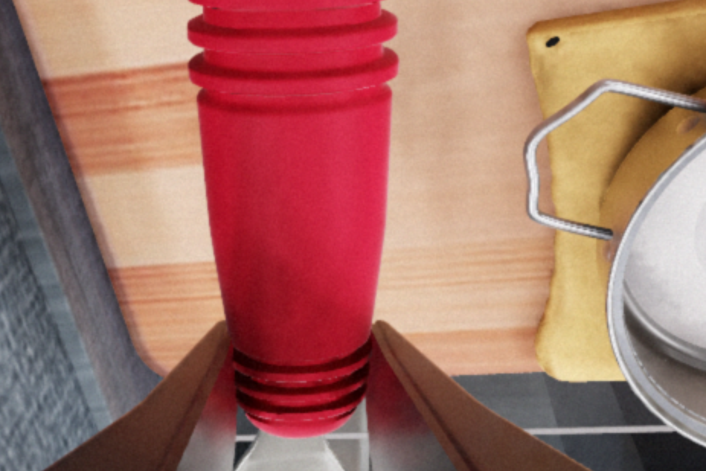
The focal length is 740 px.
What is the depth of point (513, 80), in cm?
19.3
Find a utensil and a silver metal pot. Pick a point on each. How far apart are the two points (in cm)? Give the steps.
Utensil: pixel (319, 44), depth ≈ 7.8 cm
Silver metal pot: pixel (677, 302), depth ≈ 20.2 cm
Difference across the image ≈ 11.4 cm
Depth difference = 20.2 - 7.8 = 12.4 cm
Straight-line distance = √(difference across the image² + depth difference²) = √(11.4² + 12.4²) = 16.8 cm
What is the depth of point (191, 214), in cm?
22.3
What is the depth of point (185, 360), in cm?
8.8
